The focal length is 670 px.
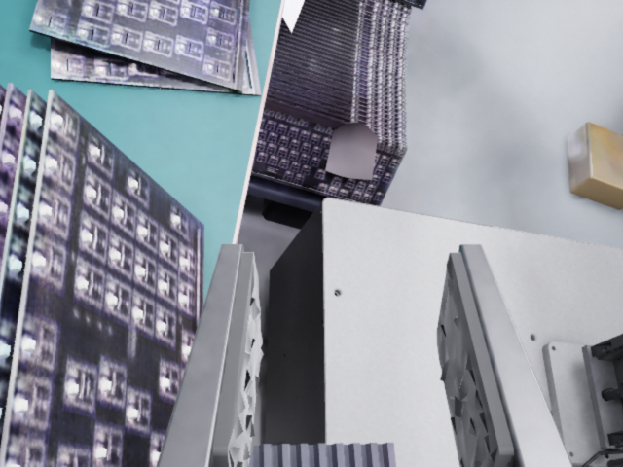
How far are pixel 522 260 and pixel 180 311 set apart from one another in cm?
82.7

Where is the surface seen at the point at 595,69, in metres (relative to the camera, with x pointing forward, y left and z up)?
(1.851, -0.784, 0.453)

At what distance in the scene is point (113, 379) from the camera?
25.6 cm

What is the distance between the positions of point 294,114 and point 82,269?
2.716 feet

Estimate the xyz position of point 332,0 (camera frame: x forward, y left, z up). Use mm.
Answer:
(1169, -36, 405)

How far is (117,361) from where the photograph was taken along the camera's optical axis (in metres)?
0.261

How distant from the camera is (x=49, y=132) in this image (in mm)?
246

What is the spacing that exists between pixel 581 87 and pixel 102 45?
5.447ft

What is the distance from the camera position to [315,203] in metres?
1.183

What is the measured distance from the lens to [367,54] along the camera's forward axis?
3.865 ft

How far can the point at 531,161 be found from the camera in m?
1.609

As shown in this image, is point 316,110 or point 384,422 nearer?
point 384,422

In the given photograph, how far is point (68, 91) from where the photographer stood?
15.40 inches

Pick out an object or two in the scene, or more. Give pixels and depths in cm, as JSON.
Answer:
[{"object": "paper slip", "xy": [359, 150], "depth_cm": 108.8}]

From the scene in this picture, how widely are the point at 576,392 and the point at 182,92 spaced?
2.536ft

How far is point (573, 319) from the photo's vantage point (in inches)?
40.59

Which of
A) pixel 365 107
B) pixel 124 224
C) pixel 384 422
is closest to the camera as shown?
pixel 124 224

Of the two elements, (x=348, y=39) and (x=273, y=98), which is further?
(x=348, y=39)
